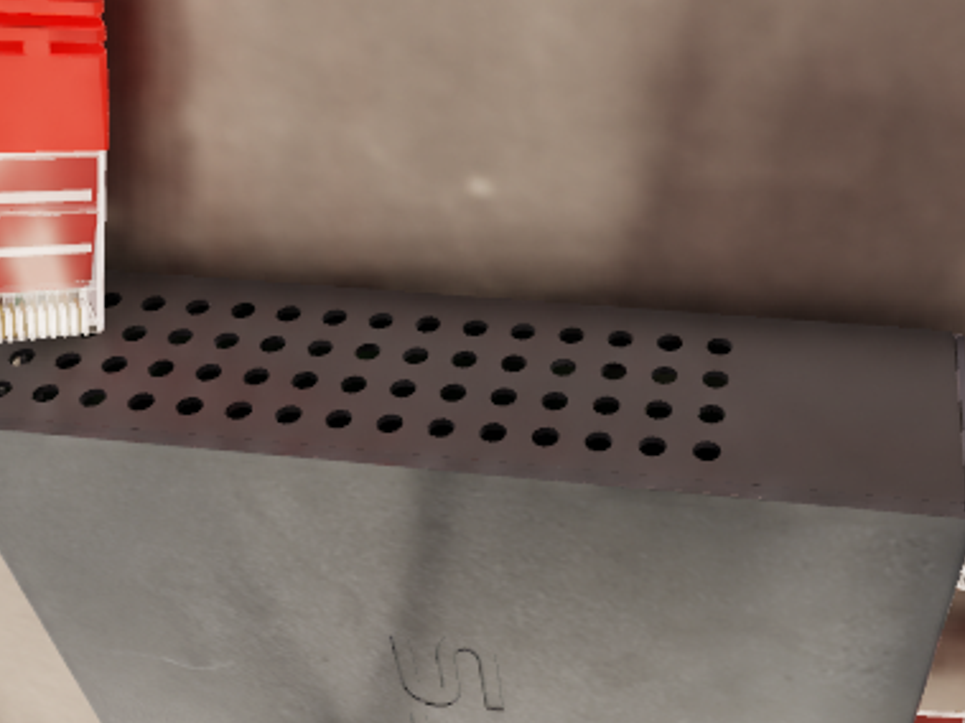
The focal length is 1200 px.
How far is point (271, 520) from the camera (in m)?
0.118
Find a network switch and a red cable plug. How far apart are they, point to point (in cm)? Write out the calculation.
Network switch: at (721, 630), depth ≈ 12.0 cm
Red cable plug: at (6, 75), depth ≈ 10.1 cm
Gap across the image ≈ 7.9 cm
Depth gap = 12.0 - 10.1 = 1.9 cm
Straight-line distance = √(gap across the image² + depth gap²) = √(7.9² + 1.9²) = 8.1 cm
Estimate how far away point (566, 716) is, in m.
0.136
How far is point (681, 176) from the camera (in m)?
0.114
